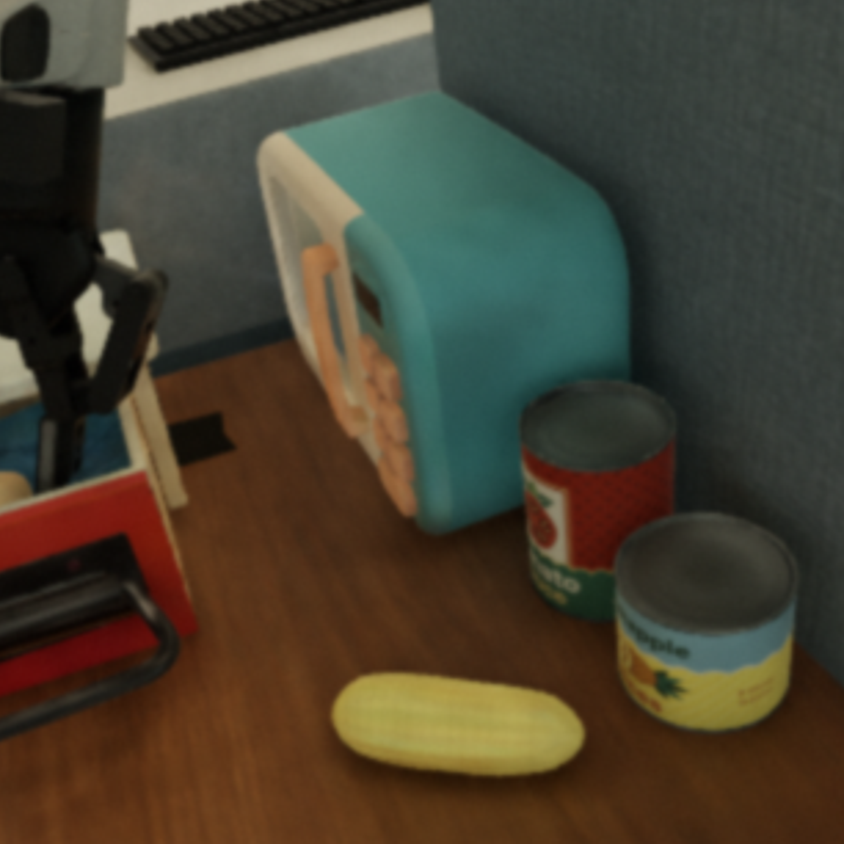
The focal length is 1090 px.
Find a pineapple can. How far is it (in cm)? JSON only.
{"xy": [688, 619], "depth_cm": 38.2}
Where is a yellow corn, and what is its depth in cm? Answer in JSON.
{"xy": [409, 707], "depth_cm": 39.3}
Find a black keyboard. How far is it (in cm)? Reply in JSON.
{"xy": [329, 1], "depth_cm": 110.3}
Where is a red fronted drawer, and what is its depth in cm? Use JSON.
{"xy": [95, 577], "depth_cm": 45.0}
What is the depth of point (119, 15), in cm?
40.0
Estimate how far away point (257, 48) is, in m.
1.068
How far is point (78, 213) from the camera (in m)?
0.418
